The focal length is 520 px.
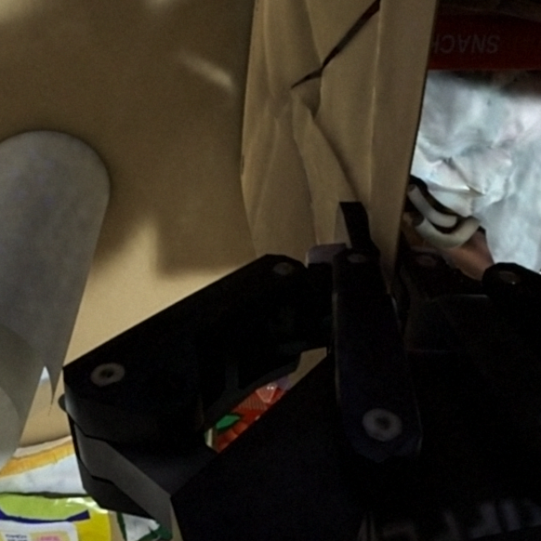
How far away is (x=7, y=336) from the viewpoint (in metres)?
0.296

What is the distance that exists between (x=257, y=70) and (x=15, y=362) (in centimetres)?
27.8

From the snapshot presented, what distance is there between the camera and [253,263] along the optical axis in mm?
123

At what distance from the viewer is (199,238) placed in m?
0.559

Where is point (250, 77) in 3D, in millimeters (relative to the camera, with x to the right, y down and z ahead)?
(-16, -165, 437)

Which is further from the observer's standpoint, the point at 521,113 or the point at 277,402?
the point at 521,113

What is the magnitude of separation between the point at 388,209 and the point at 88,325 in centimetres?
52.6

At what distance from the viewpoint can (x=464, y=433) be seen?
0.272 ft

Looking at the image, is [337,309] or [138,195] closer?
[337,309]

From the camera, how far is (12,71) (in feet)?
1.474

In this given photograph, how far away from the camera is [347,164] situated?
19.9 cm

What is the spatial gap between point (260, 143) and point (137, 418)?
0.334 metres

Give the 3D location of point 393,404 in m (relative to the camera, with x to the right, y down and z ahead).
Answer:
(0.018, 0.020, 0.078)

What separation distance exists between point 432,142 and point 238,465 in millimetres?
233

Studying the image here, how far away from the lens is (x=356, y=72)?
0.621ft

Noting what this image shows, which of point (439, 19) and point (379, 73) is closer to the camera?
point (379, 73)

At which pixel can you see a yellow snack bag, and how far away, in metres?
[26,524], 0.669 metres

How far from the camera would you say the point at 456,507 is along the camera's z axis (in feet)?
0.231
